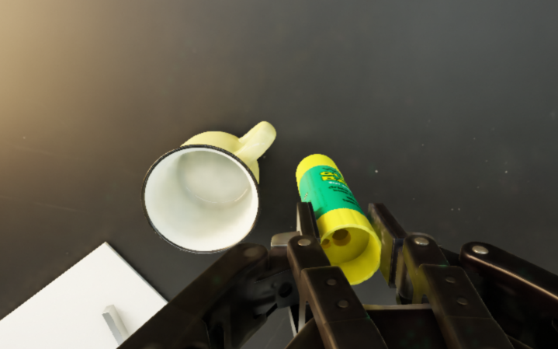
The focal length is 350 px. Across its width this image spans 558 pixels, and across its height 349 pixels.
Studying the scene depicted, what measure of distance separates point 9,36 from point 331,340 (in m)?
0.395

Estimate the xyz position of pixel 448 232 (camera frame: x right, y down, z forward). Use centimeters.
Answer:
(19.4, 6.7, 39.7)

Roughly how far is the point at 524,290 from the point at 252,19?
0.990 ft

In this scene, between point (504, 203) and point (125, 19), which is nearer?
point (125, 19)

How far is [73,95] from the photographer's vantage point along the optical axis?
34.5 centimetres

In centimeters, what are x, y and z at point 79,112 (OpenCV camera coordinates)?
(-19.5, -6.1, 34.9)

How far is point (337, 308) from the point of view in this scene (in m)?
0.085

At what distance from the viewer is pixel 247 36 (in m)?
0.330

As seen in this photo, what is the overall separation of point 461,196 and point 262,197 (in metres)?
0.220

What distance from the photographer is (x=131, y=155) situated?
363 millimetres

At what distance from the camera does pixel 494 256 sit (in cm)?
11.5

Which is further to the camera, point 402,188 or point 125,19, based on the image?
point 402,188

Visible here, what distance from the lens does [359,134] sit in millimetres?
360

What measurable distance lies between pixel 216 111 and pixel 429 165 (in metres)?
0.232

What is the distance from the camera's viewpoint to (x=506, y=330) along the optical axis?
110mm

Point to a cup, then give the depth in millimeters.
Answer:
[216, 176], 364 millimeters

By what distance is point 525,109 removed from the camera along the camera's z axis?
0.355 metres

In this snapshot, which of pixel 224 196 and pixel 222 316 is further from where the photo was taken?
pixel 224 196
